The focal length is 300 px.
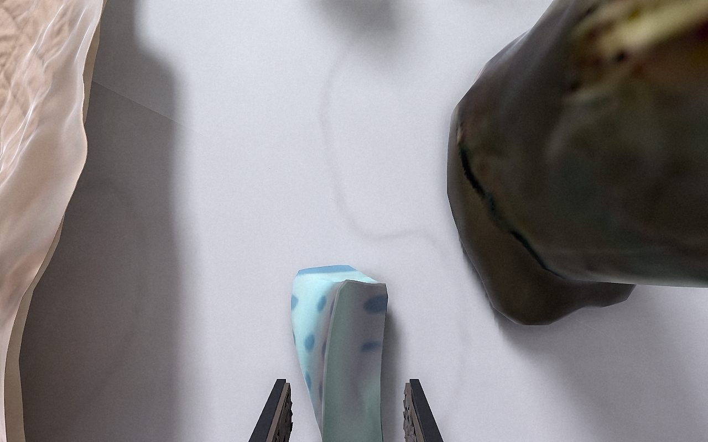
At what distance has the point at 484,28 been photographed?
0.199 m

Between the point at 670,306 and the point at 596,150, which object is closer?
the point at 596,150

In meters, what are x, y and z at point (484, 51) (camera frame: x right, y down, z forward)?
(0.087, -0.113, 0.198)

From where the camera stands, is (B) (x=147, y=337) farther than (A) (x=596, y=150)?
Yes

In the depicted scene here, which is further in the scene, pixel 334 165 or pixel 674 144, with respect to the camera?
pixel 334 165

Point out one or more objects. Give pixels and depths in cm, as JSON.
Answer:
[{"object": "small curved block", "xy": [344, 394], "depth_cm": 14.3}]

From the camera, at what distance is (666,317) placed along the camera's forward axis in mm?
179

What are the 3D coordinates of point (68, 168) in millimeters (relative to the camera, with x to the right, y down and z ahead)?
(-128, -23, 133)

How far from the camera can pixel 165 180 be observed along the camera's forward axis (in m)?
0.187

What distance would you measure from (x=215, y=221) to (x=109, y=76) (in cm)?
12.1

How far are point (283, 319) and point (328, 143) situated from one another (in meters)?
0.112

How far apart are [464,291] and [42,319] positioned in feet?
0.830

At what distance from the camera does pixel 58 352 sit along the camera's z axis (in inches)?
6.90

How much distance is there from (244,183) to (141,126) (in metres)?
0.077

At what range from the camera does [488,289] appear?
0.169 meters

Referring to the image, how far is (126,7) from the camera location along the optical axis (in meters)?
0.200

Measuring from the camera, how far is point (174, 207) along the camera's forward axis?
0.185 metres

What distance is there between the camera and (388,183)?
0.188 meters
